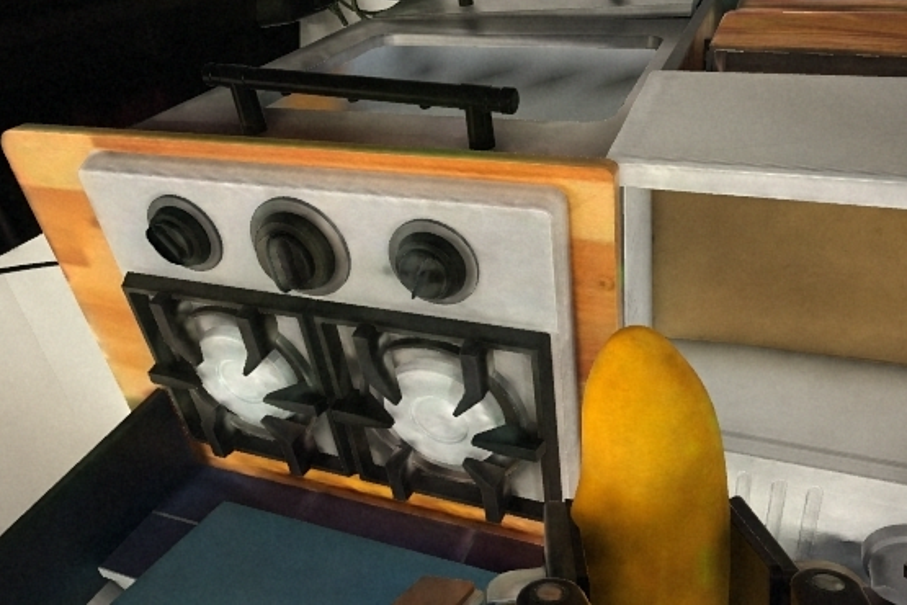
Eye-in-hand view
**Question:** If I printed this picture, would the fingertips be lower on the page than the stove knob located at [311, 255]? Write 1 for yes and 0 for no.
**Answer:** 1

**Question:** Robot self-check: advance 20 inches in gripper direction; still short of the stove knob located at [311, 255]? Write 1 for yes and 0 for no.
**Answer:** 0

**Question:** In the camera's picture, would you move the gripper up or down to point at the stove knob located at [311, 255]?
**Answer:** up

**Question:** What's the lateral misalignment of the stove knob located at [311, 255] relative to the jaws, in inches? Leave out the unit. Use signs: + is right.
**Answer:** -5.3

